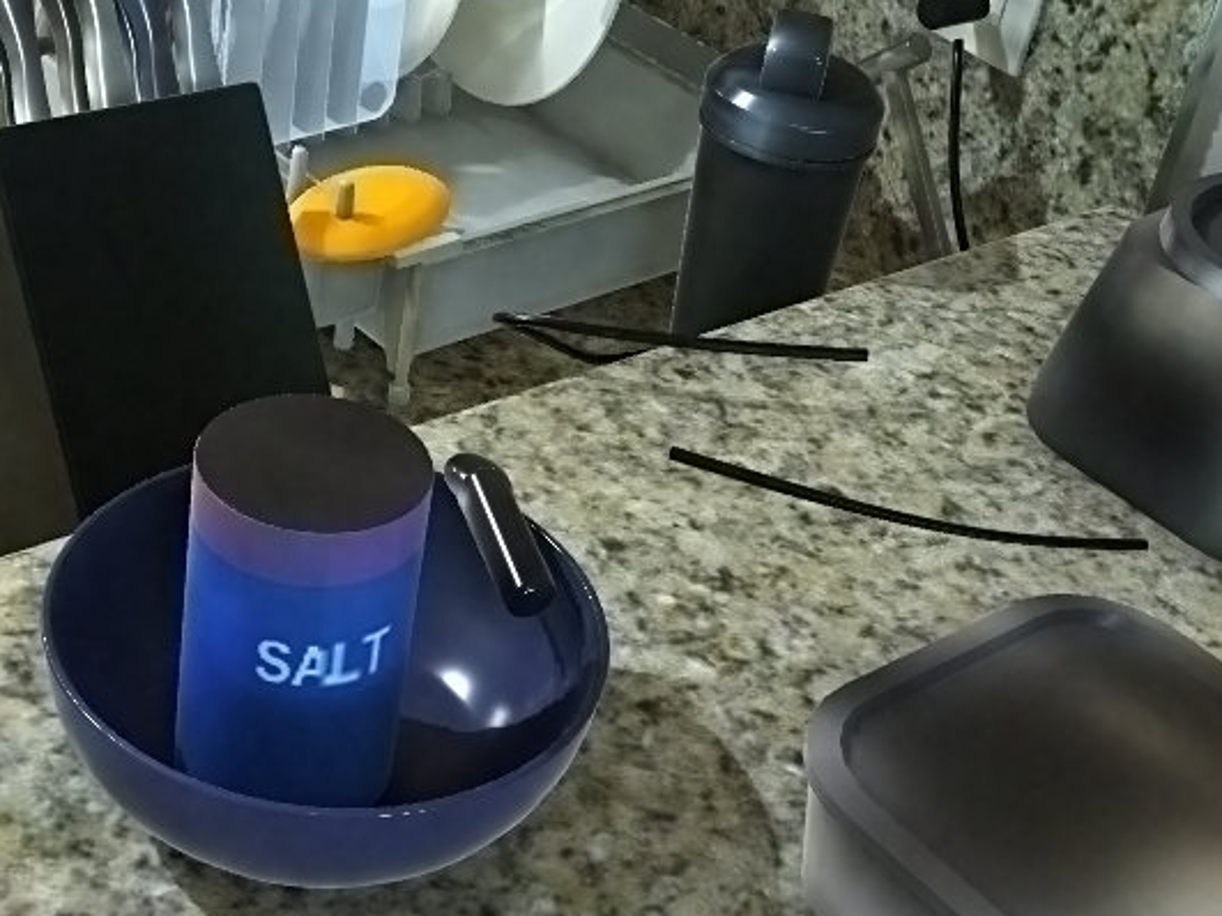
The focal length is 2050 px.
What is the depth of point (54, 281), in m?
0.81
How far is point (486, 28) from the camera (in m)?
1.31
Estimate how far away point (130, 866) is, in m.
0.63
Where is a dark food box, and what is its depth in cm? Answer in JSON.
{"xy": [1006, 901], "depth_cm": 58.5}
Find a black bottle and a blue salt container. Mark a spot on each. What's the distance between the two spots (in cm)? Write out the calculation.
Black bottle: pixel (783, 139), depth ≈ 98.2 cm
Blue salt container: pixel (304, 544), depth ≈ 58.2 cm
Gap across the image ≈ 24.9 cm
Depth gap = 98.2 - 58.2 = 40.0 cm
Distance = sqrt(gap across the image^2 + depth gap^2) = sqrt(24.9^2 + 40.0^2) = 47.1 cm
